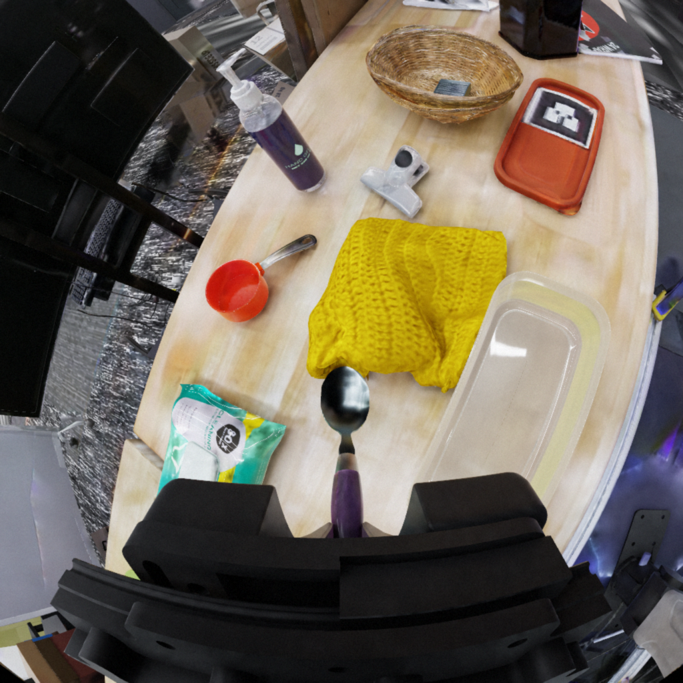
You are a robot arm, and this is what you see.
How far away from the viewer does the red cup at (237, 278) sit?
16.5 inches
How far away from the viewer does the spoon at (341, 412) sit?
8.4 inches
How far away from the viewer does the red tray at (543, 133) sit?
12.6 inches
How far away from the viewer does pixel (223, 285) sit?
16.4 inches
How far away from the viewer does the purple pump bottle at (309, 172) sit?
14.9 inches
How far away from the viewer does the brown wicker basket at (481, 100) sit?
10.8 inches
